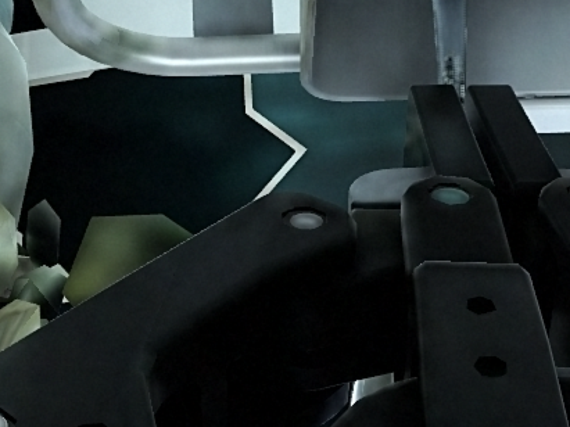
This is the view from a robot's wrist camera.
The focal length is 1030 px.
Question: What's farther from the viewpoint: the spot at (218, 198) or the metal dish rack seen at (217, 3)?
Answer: spot at (218, 198)

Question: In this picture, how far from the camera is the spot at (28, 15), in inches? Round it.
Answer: 16

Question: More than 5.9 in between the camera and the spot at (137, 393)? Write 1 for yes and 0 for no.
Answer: 0

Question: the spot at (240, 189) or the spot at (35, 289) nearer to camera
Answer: spot at (35, 289)

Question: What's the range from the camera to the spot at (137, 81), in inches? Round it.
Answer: 18

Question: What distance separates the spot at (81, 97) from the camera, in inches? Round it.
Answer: 19

